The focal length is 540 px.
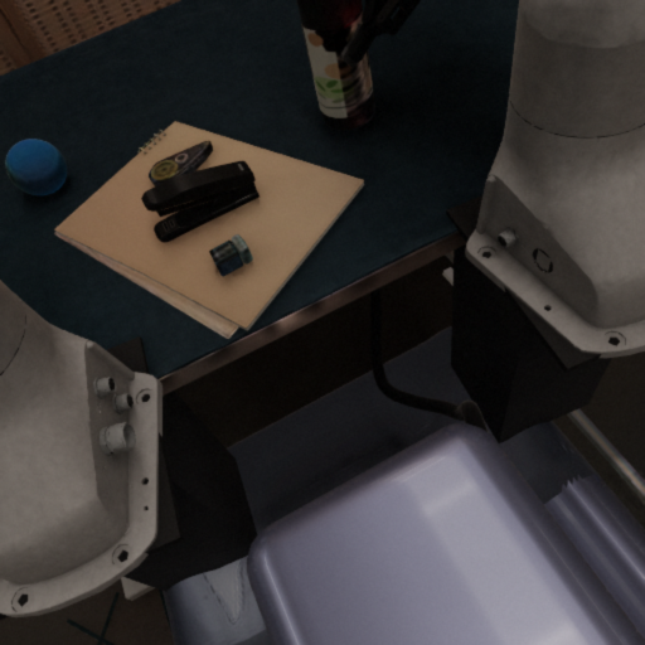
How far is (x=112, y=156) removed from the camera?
28.19 inches

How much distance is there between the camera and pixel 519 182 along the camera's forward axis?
43.9 cm

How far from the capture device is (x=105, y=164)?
2.329 feet

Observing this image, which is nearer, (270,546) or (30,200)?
(270,546)

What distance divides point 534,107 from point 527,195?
7.1cm

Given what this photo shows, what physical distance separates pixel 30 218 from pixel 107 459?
1.309 ft

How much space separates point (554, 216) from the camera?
1.382 ft

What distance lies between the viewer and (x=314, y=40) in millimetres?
568

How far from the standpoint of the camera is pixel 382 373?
27.43 inches

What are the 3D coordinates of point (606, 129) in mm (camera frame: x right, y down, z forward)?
(196, -133, 376)

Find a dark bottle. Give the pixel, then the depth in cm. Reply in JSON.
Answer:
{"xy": [348, 107], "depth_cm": 62.5}

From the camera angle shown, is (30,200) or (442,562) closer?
(442,562)

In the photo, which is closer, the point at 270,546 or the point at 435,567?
the point at 435,567

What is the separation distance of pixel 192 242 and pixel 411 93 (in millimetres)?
331

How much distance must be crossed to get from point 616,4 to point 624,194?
0.13 m

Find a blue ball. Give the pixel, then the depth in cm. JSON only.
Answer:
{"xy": [32, 160], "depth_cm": 64.2}

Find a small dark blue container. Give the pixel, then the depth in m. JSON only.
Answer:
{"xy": [219, 253], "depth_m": 0.544}

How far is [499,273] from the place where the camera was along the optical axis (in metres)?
0.49

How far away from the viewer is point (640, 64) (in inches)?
13.29

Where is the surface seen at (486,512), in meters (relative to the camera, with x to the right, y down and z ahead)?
(0.110, 0.127, 0.364)
